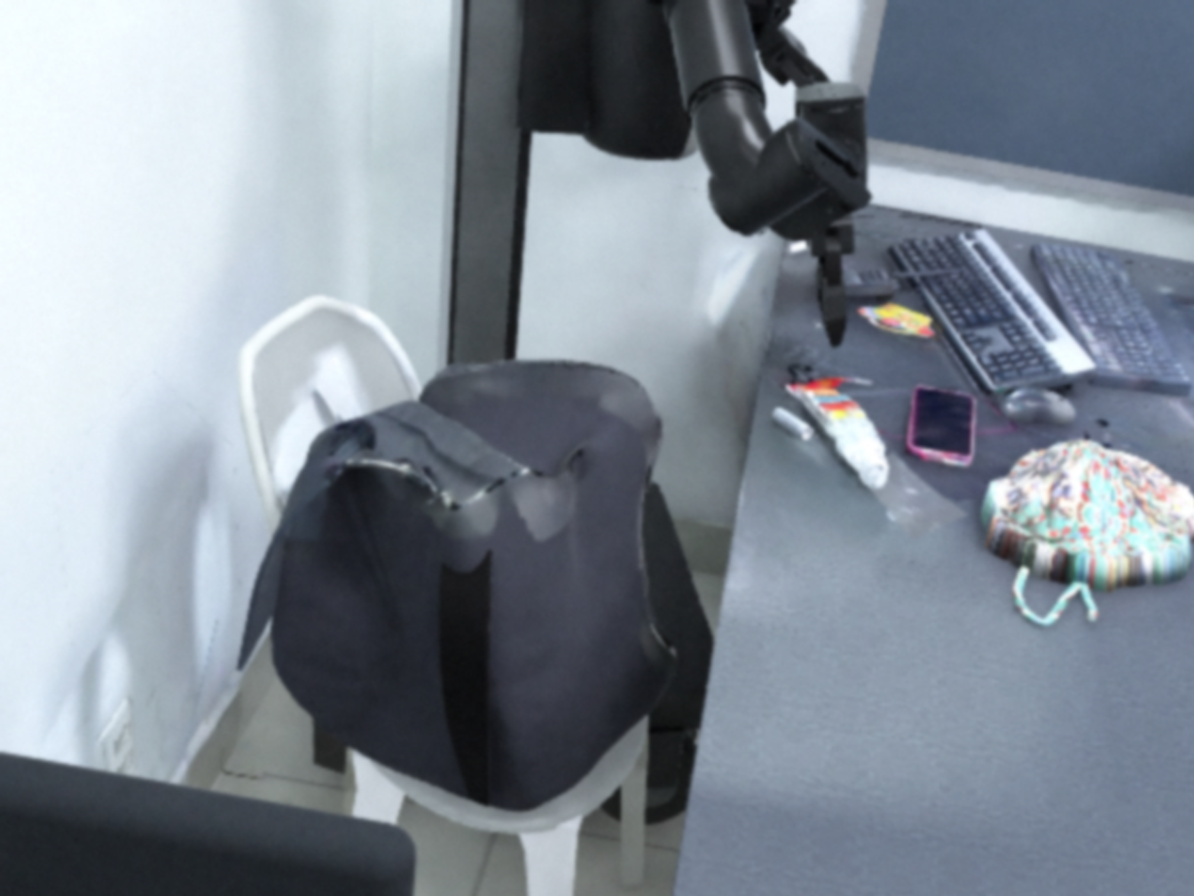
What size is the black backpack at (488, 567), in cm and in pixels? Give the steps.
Real size ≈ 51.4 cm
Edge pixels: (406, 774), (571, 359)
Size in pixels = sqrt((571 - 406)^2 + (774 - 359)^2) = 447 px
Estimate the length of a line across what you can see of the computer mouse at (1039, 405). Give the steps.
Real size ≈ 10.1 cm
Edge pixels: (994, 405), (1070, 405)
Size in pixels = 1070 - 994 = 76 px
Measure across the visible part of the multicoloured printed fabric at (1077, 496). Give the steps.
Real size ≈ 17.8 cm
Edge pixels: (1054, 445), (1120, 588)
Size in pixels = sqrt((1120 - 1054)^2 + (588 - 445)^2) = 157 px
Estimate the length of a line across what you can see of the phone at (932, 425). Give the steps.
Real size ≈ 8.2 cm
Edge pixels: (910, 422), (973, 431)
Size in pixels = sqrt((973 - 910)^2 + (431 - 422)^2) = 64 px
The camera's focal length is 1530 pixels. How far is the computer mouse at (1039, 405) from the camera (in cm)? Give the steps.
Depth = focal length * real size / size in pixels = 1530 * 10.1 / 76 = 203.3 cm
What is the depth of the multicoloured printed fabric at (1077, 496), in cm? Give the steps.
Depth = focal length * real size / size in pixels = 1530 * 17.8 / 157 = 173.5 cm
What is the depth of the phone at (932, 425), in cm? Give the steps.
Depth = focal length * real size / size in pixels = 1530 * 8.2 / 64 = 196.0 cm
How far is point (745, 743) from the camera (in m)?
1.401
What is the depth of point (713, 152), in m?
1.546
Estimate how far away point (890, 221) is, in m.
2.516
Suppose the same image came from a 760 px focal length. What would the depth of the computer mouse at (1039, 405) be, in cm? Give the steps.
Depth = focal length * real size / size in pixels = 760 * 10.1 / 76 = 101.0 cm
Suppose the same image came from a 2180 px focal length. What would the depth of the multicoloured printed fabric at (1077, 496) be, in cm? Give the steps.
Depth = focal length * real size / size in pixels = 2180 * 17.8 / 157 = 247.2 cm
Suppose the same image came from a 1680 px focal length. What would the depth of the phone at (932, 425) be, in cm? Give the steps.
Depth = focal length * real size / size in pixels = 1680 * 8.2 / 64 = 215.2 cm
